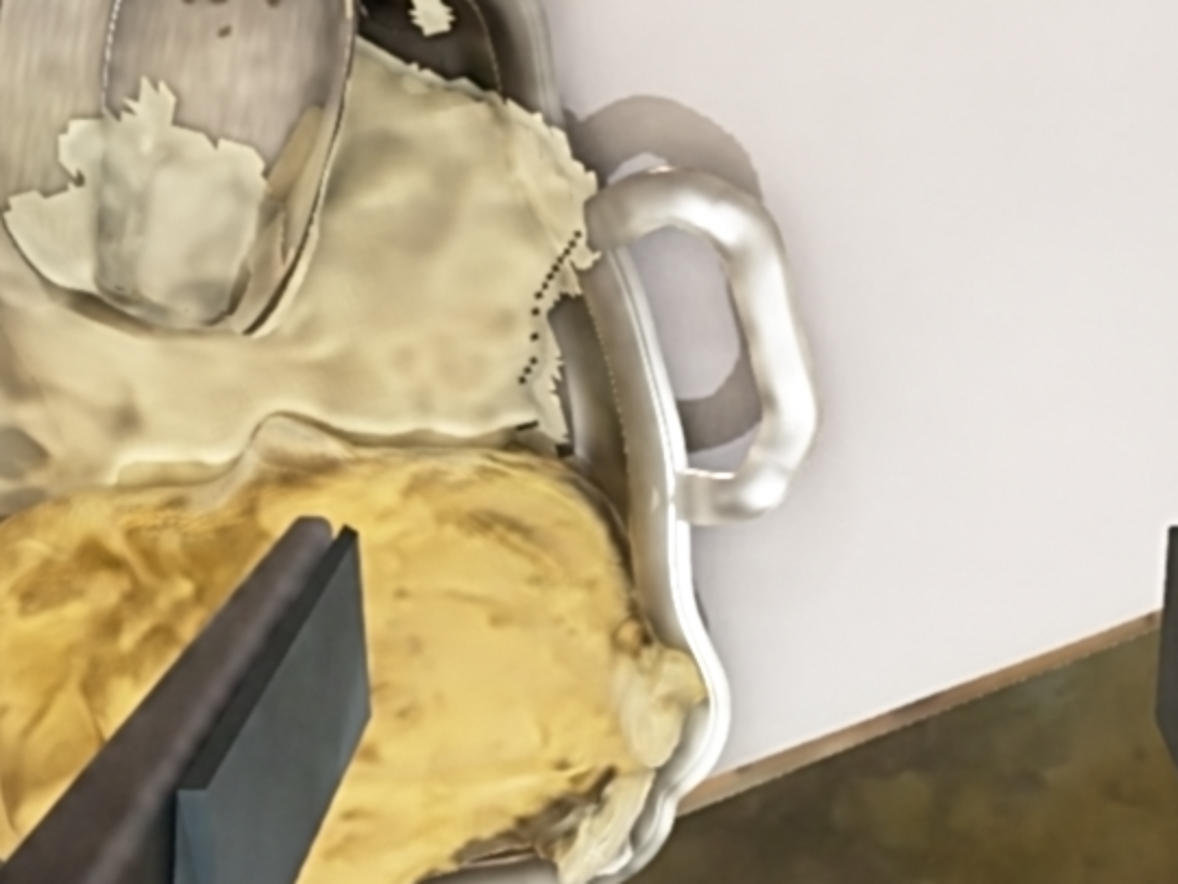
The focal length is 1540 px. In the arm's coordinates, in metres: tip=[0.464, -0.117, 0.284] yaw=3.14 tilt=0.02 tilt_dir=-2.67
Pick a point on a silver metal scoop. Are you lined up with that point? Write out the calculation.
Silver metal scoop: at (138, 131)
Where the gripper would land: (743, 113)
Offset right in the image ≈ -0.169 m
Offset up in the image ≈ 0.001 m
Image right, in the arm's axes = (cos(yaw), sin(yaw)) = (cos(3.14), sin(3.14)) = (-1.000, 0.002)
Image up, in the arm's axes = (-sin(yaw), cos(yaw)) = (-0.002, -1.000)
Move = offset right × image right + offset up × image up = -0.169 × (-1.000, 0.002) + 0.001 × (-0.002, -1.000) = (0.169, -0.001) m
Target = tip + move = (0.464, -0.117) + (0.169, -0.001) = (0.633, -0.118) m
Distance to move = √(0.169² + (-0.001)²) = 0.169 m
Lined up (within 0.02 m)? 0.169 ≥ 0.02, so no
